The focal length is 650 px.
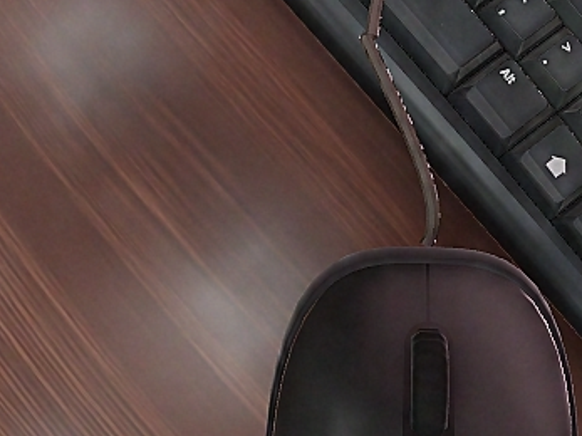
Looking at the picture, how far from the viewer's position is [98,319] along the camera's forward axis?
8.42 inches

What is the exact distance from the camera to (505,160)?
177mm

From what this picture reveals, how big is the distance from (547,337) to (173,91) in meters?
0.15

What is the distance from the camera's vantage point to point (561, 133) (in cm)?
17.0

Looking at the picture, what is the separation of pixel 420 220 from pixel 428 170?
7.7 cm

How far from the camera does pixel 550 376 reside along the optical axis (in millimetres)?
104

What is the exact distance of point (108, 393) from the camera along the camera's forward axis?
0.700 ft

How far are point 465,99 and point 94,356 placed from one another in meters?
0.15

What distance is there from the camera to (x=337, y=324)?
0.11 m

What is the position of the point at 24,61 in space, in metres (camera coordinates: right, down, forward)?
(-0.098, -0.058, 0.219)

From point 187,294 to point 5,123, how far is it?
9.3 centimetres

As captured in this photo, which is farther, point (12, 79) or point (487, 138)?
point (12, 79)

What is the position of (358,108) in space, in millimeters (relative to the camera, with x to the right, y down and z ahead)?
(20, -35, 201)

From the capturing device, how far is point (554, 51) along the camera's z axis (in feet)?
0.56

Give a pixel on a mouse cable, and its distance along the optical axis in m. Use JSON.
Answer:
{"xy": [411, 138], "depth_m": 0.123}

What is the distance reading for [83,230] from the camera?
0.21 meters

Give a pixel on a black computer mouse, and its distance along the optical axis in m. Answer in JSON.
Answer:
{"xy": [475, 389], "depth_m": 0.101}
